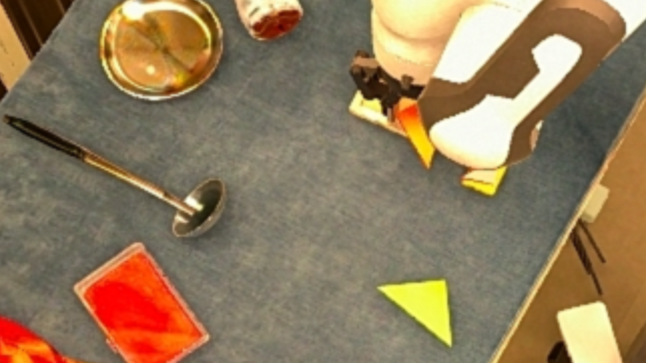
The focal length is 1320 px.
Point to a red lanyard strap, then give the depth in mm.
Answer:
(27,359), 1298 mm

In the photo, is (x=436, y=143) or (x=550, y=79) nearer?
(x=550, y=79)

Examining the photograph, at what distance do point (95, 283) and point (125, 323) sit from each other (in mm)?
54

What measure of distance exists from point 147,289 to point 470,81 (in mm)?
482

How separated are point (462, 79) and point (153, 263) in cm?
46.1

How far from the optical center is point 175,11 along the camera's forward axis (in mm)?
1460

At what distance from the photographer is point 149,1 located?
1.460 meters

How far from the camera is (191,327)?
1314 mm

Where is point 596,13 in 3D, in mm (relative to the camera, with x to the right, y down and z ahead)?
(181, -111, 867)

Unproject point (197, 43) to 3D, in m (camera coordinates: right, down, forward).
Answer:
(-0.138, -0.152, 1.443)

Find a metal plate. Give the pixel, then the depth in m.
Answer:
(169, 45), 1.444 m

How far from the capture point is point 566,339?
6.008ft

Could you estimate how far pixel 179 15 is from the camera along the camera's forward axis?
1.457 metres

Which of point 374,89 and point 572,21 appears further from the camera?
point 374,89

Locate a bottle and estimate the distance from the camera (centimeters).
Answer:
[259,13], 138.7 centimeters

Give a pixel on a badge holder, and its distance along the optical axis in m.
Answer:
(123, 305), 1.326 m

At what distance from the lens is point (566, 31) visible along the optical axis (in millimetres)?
885

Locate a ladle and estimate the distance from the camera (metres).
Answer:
(195, 209), 1.367 metres

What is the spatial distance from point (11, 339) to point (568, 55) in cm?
67.6

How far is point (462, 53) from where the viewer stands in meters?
1.037

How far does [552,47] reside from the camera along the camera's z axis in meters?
0.904

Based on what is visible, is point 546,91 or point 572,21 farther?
point 546,91
